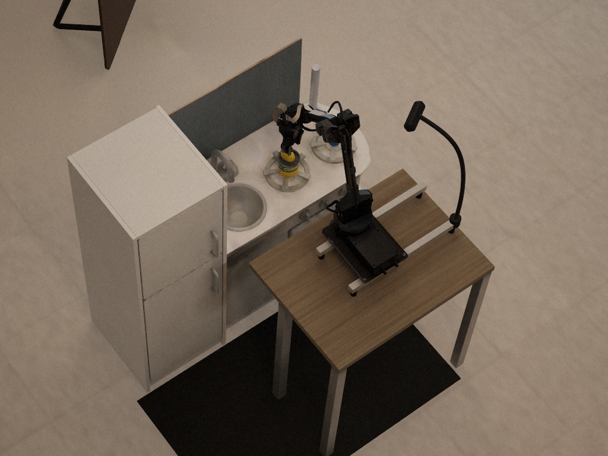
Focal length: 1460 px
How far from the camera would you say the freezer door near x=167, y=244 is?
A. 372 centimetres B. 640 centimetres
A

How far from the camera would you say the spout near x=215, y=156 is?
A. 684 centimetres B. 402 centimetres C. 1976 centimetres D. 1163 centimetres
B

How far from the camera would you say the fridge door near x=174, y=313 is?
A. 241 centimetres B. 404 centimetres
B

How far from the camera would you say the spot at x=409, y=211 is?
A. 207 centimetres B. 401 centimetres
B

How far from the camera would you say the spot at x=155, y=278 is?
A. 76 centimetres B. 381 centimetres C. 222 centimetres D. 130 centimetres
B

